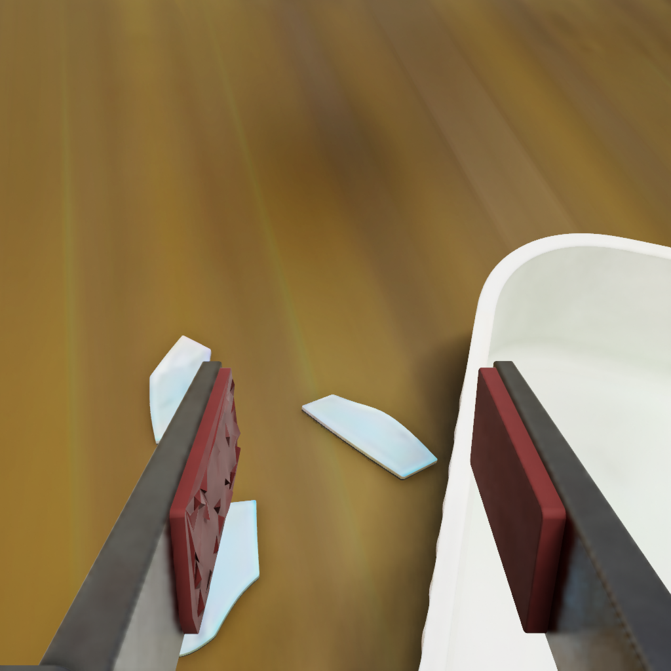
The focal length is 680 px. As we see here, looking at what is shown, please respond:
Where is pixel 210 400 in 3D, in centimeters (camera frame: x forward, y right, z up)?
(11.3, -2.1, -1.1)

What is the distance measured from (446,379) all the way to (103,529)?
150 millimetres

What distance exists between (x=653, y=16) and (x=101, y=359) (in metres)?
0.504

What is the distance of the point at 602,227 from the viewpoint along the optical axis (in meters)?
0.369

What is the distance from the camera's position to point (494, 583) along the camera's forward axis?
0.236m

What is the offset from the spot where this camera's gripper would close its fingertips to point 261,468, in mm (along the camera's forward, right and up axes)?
(131, -33, -36)

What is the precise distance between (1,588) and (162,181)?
0.213 m

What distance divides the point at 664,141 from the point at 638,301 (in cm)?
20.4

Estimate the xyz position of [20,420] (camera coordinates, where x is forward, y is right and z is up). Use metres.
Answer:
(0.263, -0.122, -0.033)

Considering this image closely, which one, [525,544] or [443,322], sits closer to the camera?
[525,544]

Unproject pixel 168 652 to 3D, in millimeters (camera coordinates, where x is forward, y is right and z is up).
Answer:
(86, -21, -40)

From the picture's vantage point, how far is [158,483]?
0.297 ft

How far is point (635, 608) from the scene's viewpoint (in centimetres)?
7.1

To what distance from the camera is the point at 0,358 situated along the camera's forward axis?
28.0 cm

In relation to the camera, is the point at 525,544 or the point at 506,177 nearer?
the point at 525,544

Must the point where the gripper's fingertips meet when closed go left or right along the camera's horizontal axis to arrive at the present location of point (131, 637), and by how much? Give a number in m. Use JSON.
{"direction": "left", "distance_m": 0.025}

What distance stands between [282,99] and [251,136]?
4.3 cm

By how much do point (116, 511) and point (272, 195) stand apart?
18.5 cm

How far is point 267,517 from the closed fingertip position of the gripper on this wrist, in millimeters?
133

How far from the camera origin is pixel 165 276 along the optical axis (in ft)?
1.037

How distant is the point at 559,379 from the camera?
0.294 meters

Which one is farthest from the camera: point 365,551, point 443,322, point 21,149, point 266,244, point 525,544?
point 21,149

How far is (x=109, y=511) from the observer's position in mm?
244

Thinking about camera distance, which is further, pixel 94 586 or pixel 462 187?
pixel 462 187

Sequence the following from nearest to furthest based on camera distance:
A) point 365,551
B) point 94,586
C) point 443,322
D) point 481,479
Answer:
point 94,586, point 481,479, point 365,551, point 443,322

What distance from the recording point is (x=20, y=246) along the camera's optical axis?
12.57 inches

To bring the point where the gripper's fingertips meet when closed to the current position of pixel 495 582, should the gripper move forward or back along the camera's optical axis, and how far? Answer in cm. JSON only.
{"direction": "forward", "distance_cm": 10.7}
